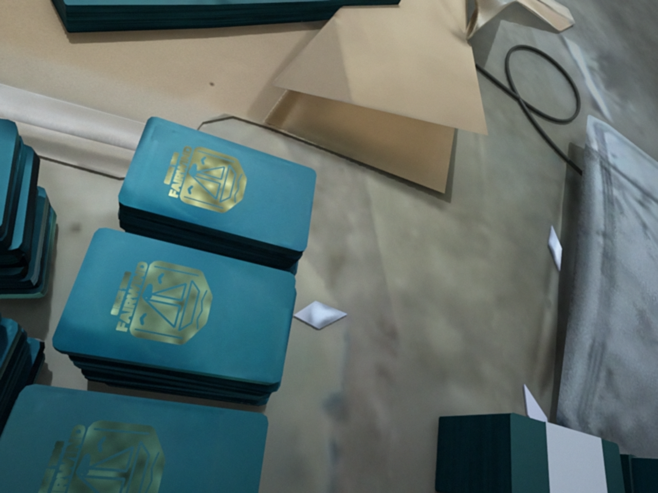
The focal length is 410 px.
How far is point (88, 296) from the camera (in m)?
0.159
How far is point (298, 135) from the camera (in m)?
0.328
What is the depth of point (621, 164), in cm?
45.1
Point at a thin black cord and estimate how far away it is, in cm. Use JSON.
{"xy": [520, 101], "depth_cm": 47.5}
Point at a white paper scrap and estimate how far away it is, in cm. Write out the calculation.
Pixel: (315, 313)
Edge pixels: (315, 327), (324, 304)
Apparent size = sqrt((324 - 315)^2 + (327 - 304)^2) = 25 px
Real size: about 1.7 cm
Depth = focal length * real size / apparent size = 410 * 1.7 / 25 = 27.9 cm
